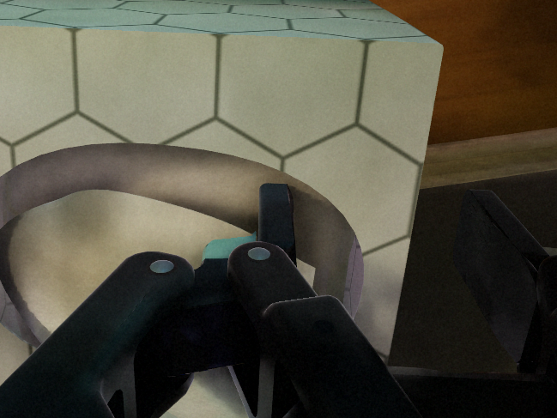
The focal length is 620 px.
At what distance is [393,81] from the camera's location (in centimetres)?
12.4

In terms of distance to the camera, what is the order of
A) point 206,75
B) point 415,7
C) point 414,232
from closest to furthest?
point 206,75 → point 414,232 → point 415,7

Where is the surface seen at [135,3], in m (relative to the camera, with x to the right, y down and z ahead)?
(-0.038, -0.055, 0.160)

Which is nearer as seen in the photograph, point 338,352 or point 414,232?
point 338,352

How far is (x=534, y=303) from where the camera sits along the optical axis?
0.12m

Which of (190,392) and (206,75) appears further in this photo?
(190,392)

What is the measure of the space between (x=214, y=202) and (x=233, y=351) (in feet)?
0.16

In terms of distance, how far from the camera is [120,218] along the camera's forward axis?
13.6 centimetres

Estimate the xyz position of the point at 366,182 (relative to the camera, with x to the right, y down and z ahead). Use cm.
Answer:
(1.8, -0.6, 13.3)

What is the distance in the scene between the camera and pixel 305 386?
84 millimetres

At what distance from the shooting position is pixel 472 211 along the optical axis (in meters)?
0.16

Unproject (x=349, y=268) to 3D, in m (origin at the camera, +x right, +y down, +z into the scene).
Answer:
(0.024, 0.020, 0.213)

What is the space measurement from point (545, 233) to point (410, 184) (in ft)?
2.20

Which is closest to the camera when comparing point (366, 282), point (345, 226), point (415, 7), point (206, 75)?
point (206, 75)

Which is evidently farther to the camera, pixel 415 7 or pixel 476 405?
pixel 415 7

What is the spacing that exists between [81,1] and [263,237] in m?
0.08

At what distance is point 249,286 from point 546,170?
871 millimetres

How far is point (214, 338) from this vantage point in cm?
11.7

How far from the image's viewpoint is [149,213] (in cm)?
13.6

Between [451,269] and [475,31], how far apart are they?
1.273 feet

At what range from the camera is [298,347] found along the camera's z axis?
0.09m

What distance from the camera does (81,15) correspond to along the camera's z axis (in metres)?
0.13

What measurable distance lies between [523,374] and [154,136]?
3.15 inches
